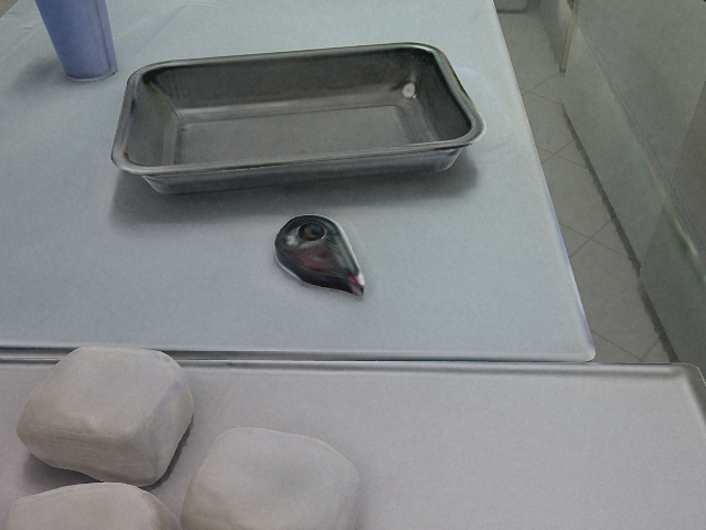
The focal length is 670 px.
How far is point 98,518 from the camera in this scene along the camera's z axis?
312mm

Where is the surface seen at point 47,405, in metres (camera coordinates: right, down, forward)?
(-0.163, 0.075, 0.358)

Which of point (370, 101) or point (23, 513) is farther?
point (370, 101)

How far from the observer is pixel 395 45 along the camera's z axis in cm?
68.6

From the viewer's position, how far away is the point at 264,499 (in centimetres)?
32.3

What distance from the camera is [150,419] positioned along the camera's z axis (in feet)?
1.159

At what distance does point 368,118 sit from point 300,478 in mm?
422

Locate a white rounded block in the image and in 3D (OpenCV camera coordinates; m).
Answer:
(134, 435), at (-0.114, 0.088, 0.347)

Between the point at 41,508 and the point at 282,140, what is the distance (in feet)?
1.326

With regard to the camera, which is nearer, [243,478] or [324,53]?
[243,478]

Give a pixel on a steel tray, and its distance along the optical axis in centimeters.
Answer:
[416,118], 66.5 centimeters

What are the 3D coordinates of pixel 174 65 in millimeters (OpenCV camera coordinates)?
(-178, -198, 666)

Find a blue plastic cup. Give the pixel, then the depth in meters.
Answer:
[78,39], 0.715 meters

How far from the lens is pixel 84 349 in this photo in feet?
1.258

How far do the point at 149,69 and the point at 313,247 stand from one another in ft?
0.972

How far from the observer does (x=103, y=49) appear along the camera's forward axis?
73.7cm

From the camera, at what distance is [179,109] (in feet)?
2.219

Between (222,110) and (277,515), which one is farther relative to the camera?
(222,110)

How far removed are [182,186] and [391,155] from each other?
17.3 cm

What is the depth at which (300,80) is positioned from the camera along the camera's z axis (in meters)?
0.683
